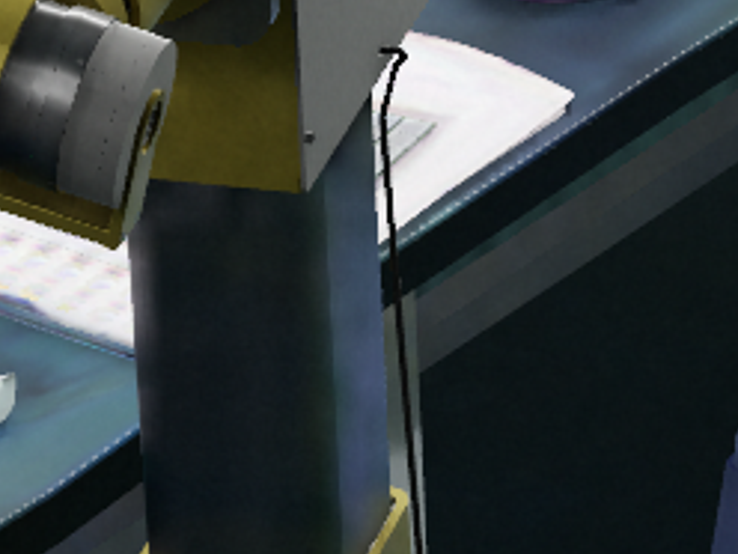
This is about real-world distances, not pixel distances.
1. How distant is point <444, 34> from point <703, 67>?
Around 19 cm, point to point.
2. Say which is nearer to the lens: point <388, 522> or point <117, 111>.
Point <117, 111> is closer to the camera.
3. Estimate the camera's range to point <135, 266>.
396 cm.
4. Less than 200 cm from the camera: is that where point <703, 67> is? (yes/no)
No.
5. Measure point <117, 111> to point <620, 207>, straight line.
237 cm
